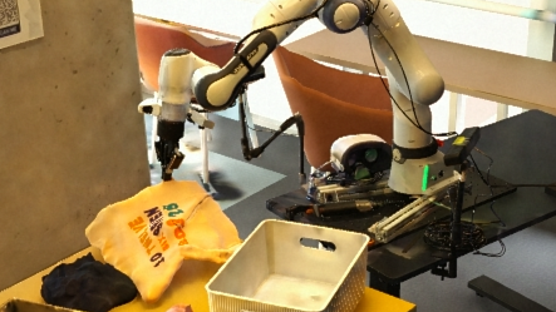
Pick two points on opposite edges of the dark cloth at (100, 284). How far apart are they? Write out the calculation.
True span ≈ 22.8 cm
Endpoints: (49, 274), (137, 292)
Span in pixels = √((137 − 49)² + (292 − 274)²) = 90 px
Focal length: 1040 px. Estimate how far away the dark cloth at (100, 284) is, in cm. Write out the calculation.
Distance from the camera = focal length × true span / span in pixels = 1040 × 22.8 / 90 = 263.5 cm
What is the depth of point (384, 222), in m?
2.901
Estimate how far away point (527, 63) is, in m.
4.194
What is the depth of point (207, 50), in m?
4.707
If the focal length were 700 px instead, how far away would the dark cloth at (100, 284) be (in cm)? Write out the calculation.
Distance from the camera = focal length × true span / span in pixels = 700 × 22.8 / 90 = 177.3 cm
